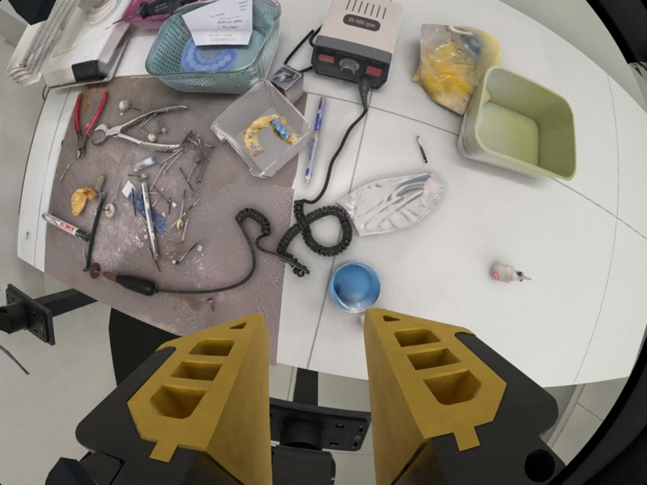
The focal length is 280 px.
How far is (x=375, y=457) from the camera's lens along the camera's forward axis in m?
0.066

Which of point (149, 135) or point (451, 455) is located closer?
point (451, 455)

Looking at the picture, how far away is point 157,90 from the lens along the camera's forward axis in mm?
343

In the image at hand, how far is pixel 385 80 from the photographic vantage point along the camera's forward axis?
30.9 cm

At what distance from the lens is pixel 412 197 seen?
0.334 m

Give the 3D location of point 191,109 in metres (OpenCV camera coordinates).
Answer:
(-0.195, -0.196, 0.347)

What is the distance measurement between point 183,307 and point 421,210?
0.357 meters

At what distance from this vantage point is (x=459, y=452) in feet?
0.094

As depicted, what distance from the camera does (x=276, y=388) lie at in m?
1.115

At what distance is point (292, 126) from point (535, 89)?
1.198ft

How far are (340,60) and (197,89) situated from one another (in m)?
0.199

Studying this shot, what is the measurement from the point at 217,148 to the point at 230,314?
23.2 centimetres

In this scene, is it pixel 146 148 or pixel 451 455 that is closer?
pixel 451 455

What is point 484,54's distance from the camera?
0.292m

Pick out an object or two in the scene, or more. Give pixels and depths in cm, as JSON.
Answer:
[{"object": "pen", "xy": [315, 136], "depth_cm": 34.3}, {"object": "blue plastic cup", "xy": [355, 292], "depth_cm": 36.0}, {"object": "black coiled cord", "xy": [292, 233], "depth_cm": 33.5}, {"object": "crumpled plastic bag", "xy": [381, 197], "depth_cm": 33.5}, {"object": "pale green bin", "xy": [534, 124], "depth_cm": 35.0}, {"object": "white marker", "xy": [67, 228], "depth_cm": 33.6}]

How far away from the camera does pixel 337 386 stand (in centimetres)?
111.7

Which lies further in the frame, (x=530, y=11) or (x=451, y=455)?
(x=530, y=11)

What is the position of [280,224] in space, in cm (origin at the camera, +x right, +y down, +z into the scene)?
(-5.6, -2.4, 35.8)
